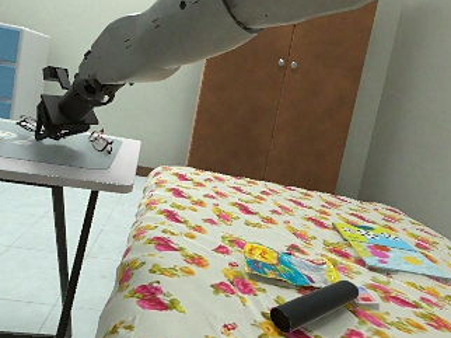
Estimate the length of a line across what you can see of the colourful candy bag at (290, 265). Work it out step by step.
Physical size ≈ 21.3 cm
Edges: (243, 256), (338, 276)
Size in the image = √((338 − 243)² + (276 − 256)²) = 97 px
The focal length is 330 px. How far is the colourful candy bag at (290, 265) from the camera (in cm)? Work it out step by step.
Distance = focal length × physical size / size in the image = 330 × 21.3 / 97 = 72.5 cm
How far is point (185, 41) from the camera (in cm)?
40.5
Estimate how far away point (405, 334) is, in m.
0.580
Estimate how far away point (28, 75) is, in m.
2.145
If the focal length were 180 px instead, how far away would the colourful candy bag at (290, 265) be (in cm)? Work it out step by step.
Distance = focal length × physical size / size in the image = 180 × 21.3 / 97 = 39.5 cm
